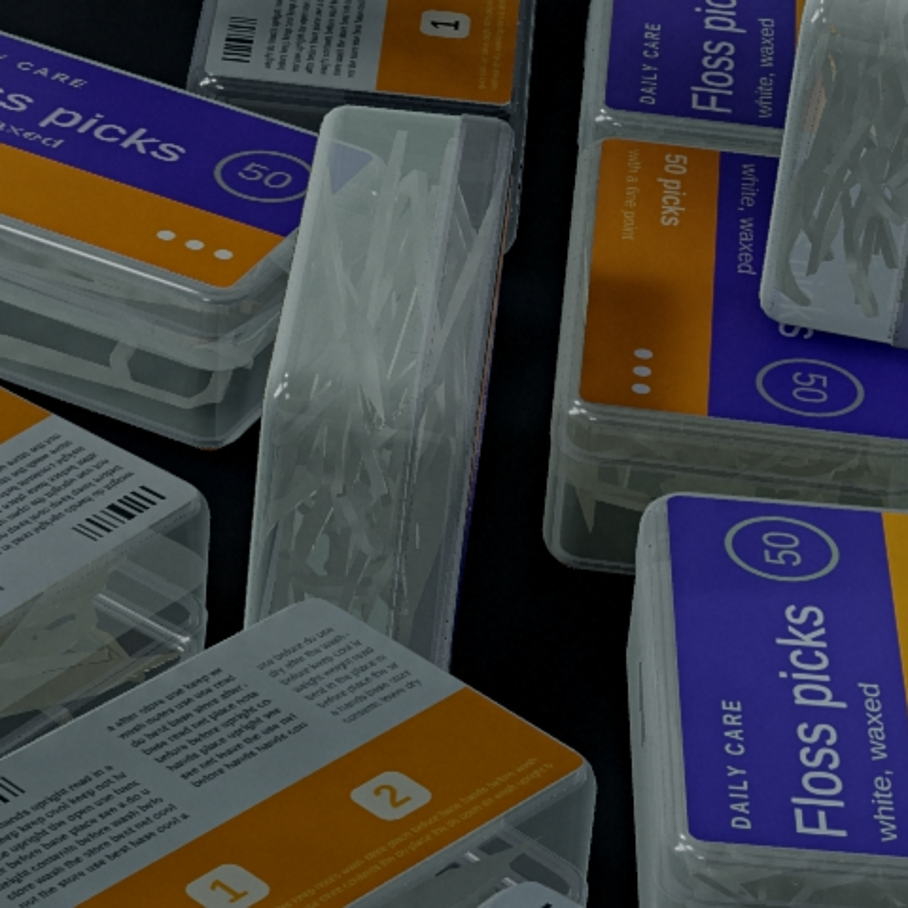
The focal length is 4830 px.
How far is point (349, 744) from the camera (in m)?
0.63
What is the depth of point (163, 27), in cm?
85.8
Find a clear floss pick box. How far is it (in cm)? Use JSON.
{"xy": [409, 235], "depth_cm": 69.0}
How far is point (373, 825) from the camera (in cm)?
61.8
